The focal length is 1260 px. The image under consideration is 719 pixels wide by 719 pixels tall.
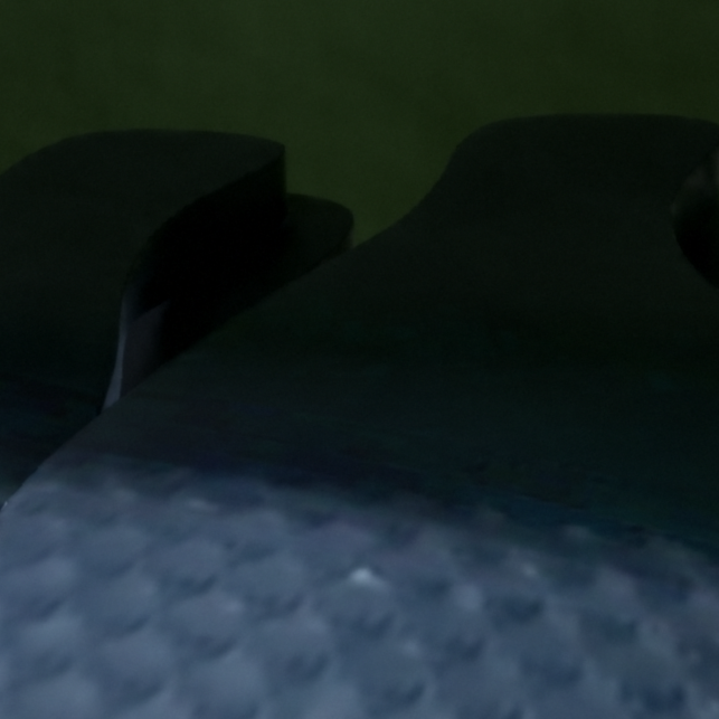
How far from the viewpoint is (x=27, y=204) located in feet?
0.880

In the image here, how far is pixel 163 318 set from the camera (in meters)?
0.254

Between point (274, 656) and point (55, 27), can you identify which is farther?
point (55, 27)

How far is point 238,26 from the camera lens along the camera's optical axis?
0.850m

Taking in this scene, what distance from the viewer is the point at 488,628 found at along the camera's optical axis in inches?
4.45

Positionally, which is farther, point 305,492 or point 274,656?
point 305,492

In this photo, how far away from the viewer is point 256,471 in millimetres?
135

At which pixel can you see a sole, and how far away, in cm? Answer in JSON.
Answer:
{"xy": [351, 597], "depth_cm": 11.6}

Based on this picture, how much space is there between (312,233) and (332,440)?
171 mm

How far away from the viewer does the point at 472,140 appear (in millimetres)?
292

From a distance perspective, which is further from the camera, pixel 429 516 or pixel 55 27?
pixel 55 27

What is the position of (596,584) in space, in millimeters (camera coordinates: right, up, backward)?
(22, -20, -118)

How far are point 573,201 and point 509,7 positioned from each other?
60.6 centimetres

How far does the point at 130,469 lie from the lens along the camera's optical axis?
138 mm

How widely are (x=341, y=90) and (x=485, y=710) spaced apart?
2.558ft

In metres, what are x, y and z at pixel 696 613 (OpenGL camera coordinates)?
(0.030, -0.022, -0.115)

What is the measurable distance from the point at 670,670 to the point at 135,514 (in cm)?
5.3

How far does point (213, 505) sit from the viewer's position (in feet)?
0.422
